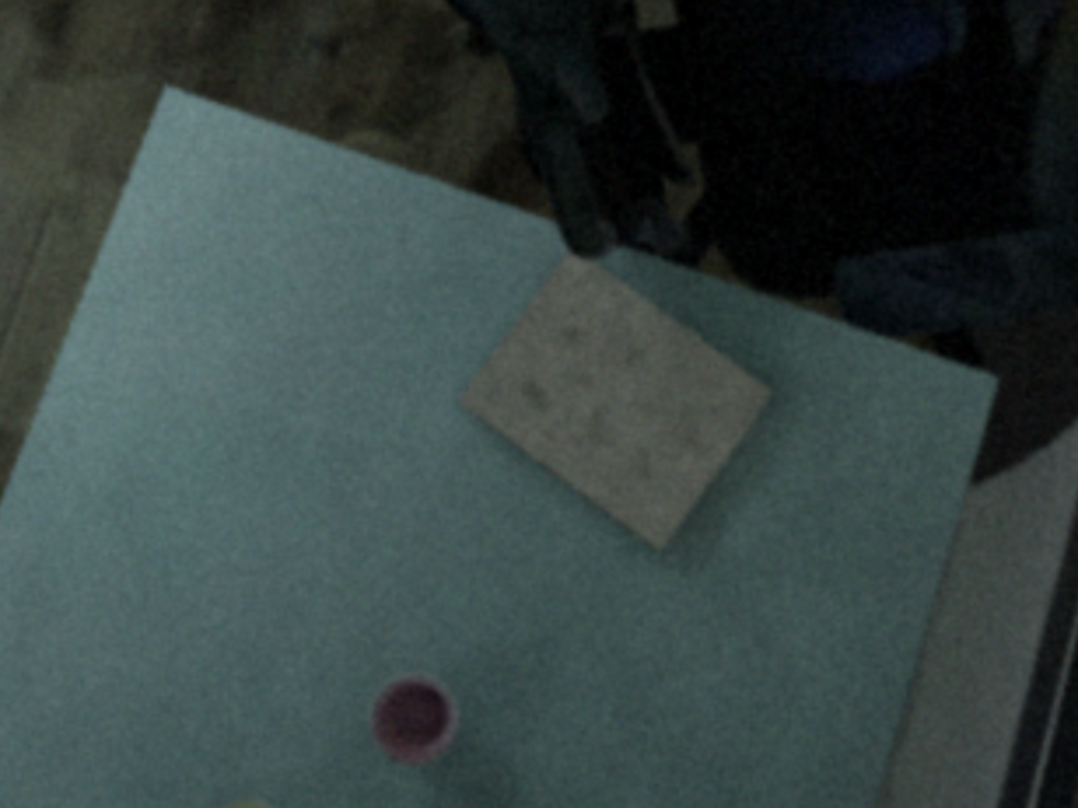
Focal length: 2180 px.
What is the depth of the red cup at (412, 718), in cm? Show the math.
Actual size ≈ 7.3 cm
Opposite edges: (381, 750), (446, 685)
Size in pixels = √((446 - 381)² + (750 - 685)²) = 92 px
Depth = focal length · actual size / size in pixels = 2180 · 7.3 / 92 = 173.0 cm
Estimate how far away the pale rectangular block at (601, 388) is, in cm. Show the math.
Actual size ≈ 21.9 cm
Opposite edges: (514, 325), (717, 472)
Size in pixels = √((717 - 514)² + (472 - 325)²) = 251 px
Depth = focal length · actual size / size in pixels = 2180 · 21.9 / 251 = 190.2 cm
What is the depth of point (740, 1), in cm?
233.3
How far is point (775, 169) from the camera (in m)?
2.297
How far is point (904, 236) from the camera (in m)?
2.287
